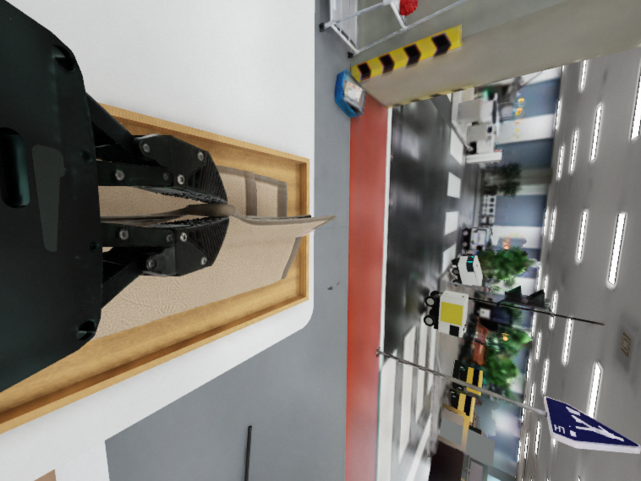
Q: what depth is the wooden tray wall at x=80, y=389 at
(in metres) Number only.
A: 0.222
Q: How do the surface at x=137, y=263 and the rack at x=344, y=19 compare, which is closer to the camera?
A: surface at x=137, y=263
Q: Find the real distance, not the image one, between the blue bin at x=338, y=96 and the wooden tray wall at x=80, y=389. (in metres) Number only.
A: 2.076
